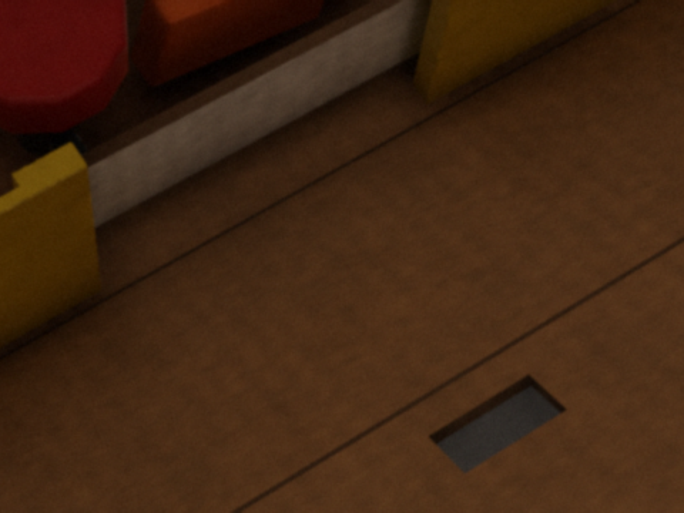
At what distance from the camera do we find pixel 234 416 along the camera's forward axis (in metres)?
0.300

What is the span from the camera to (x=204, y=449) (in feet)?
0.971

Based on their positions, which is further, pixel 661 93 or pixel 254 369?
pixel 661 93

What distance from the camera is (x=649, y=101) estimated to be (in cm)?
33.6

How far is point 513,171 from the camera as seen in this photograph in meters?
0.330

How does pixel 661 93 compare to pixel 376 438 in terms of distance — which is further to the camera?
pixel 661 93

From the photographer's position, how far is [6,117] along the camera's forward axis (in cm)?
30.1

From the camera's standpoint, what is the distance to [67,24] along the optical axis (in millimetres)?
302

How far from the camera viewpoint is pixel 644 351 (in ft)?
0.957

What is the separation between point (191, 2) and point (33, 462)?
0.268ft

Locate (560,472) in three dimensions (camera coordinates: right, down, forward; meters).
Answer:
(0.032, 0.032, 0.277)

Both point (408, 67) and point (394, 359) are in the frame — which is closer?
point (394, 359)

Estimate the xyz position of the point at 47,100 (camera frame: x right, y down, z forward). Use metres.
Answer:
(-0.046, -0.025, 0.297)

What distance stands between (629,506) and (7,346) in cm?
11.4

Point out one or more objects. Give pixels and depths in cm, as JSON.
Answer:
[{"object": "hood", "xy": [34, 238], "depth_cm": 29.3}]

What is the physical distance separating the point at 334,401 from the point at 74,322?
54 millimetres

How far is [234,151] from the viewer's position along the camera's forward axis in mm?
339

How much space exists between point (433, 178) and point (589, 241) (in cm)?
3.4
